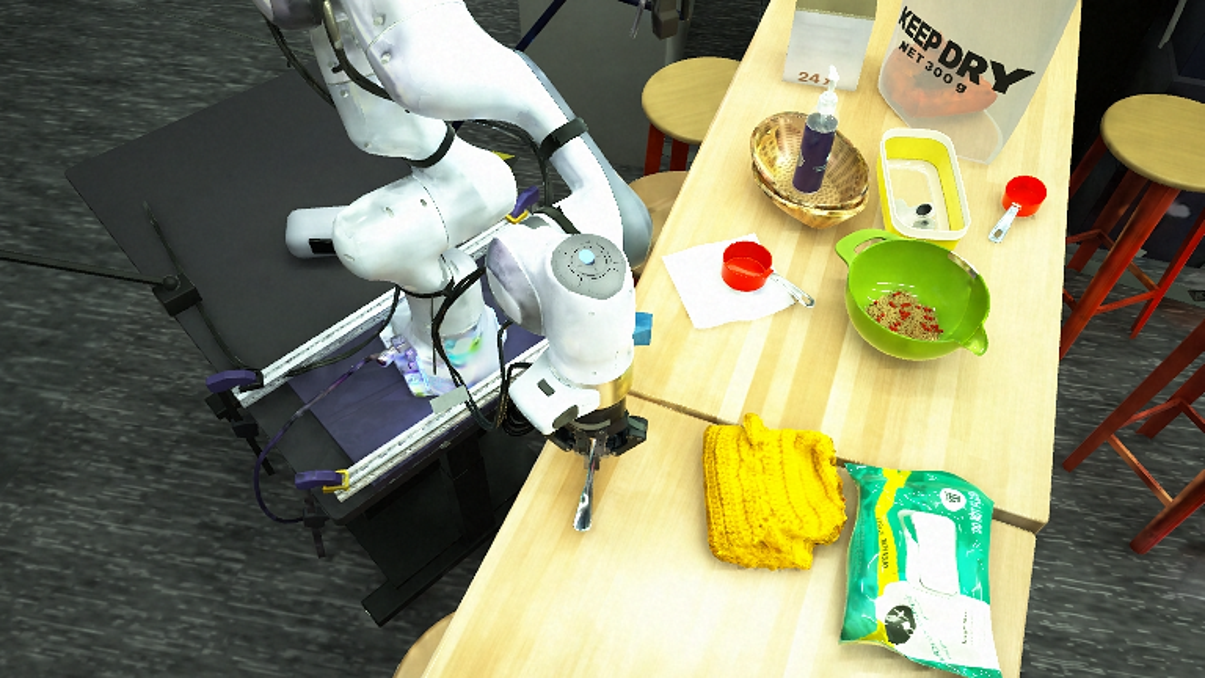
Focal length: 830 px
Input: Can I get the width of the green bowl at (945, 292)? No need to be exact.
Output: Approximately 0.2 m.
Input: Of the brown wicker basket at (841, 193) and the yellow cloth at (747, 476), which lies nearer to the camera?
Output: It's the yellow cloth.
Input: Looking at this photo, what's the depth of the green bowl at (945, 292)? No need to be exact.
Output: Estimated at 1.2 m.
Input: Can you tell whether the yellow cloth at (747, 476) is broader than 0.25 m?
Output: No.
